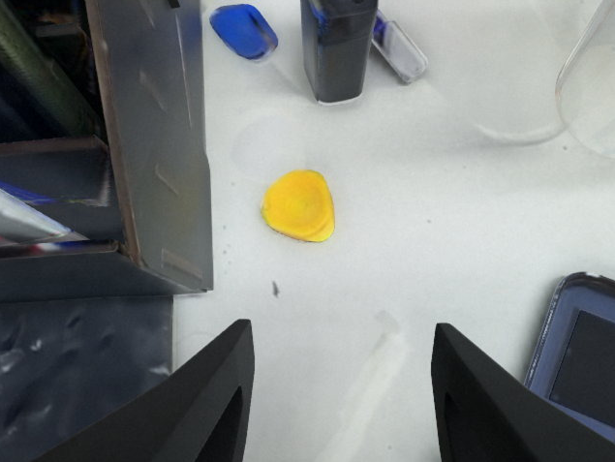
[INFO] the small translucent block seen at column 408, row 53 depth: 20 cm
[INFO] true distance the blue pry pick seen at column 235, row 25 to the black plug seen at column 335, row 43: 8 cm
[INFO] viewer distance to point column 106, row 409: 19 cm
